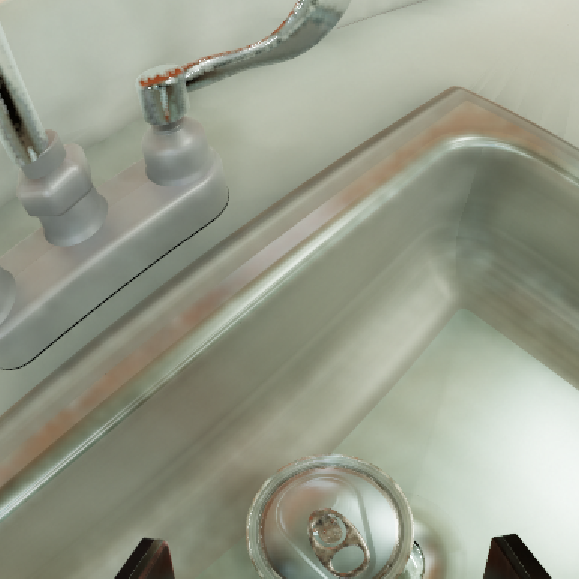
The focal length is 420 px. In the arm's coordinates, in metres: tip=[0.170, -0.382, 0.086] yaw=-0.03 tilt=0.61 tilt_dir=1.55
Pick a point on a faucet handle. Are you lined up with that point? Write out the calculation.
Faucet handle: pixel (164, 107)
Going straight down, the gripper lands at: (330, 549)
Gap right in the image ≈ -0.061 m
Gap up in the image ≈ 0.133 m
Image right, in the arm's axes = (cos(yaw), sin(yaw)) = (cos(-0.03), sin(-0.03)) = (1.000, -0.030)
Image up, in the arm's axes = (-sin(yaw), cos(yaw)) = (0.030, 1.000)
Move = gap right · image right + gap up · image up = -0.061 · (1.000, -0.030) + 0.133 · (0.030, 1.000) = (-0.057, 0.135) m
Target = tip + move = (0.170, -0.382) + (-0.057, 0.135) = (0.113, -0.247) m
Length of the move = √((-0.057)² + 0.135²) = 0.147 m
Lined up (within 0.02 m)? 0.147 ≥ 0.02, so no
